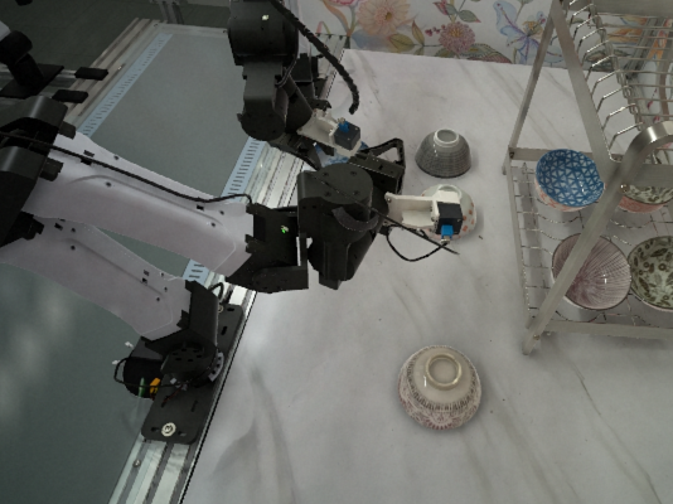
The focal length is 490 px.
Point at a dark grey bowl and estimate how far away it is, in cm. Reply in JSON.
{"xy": [434, 155], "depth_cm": 93.0}
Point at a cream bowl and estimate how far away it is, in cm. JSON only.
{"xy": [455, 398], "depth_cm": 62.1}
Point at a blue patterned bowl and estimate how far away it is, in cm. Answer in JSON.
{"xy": [562, 185], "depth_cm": 86.5}
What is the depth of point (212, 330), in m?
0.582
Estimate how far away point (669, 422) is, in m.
0.654
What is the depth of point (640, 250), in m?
0.730
